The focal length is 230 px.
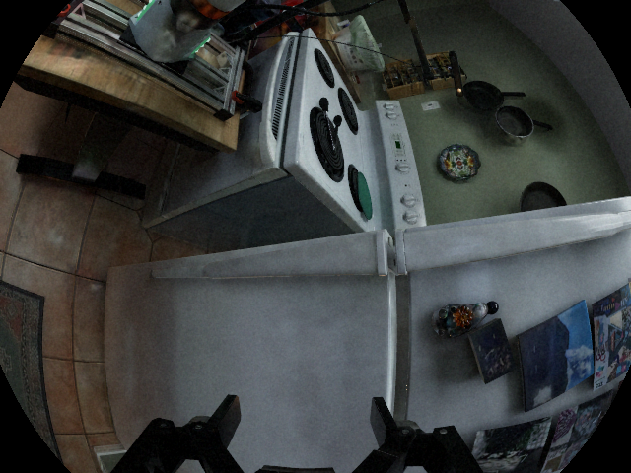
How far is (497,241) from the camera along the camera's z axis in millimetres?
145

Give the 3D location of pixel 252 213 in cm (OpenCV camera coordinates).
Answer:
(-20.4, -7.5, 74.3)

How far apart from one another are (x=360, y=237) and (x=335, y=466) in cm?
26.2

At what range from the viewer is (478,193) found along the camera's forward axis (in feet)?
2.882

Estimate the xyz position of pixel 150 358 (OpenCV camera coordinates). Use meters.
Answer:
(-0.375, 0.276, 0.389)

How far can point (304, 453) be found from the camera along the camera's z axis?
19.5 centimetres

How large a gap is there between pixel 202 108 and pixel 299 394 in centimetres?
58.6

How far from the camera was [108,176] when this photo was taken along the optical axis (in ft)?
2.103

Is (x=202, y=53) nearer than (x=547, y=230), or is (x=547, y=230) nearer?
(x=547, y=230)

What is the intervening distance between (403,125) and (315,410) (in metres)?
1.184

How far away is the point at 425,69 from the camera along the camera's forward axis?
625 mm

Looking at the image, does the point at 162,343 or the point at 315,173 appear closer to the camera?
the point at 162,343

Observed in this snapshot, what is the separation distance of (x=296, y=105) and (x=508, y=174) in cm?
99.9

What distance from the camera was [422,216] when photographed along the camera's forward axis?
2.854 ft

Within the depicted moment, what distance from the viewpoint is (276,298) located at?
0.271m

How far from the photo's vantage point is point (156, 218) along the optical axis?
78.2cm

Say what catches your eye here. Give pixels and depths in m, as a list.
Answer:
- flower magnet (463, 317): 0.161 m
- blue postcard (541, 352): 0.120 m
- pale container (375, 63): 1.018 m

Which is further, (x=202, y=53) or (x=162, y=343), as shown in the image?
(x=202, y=53)
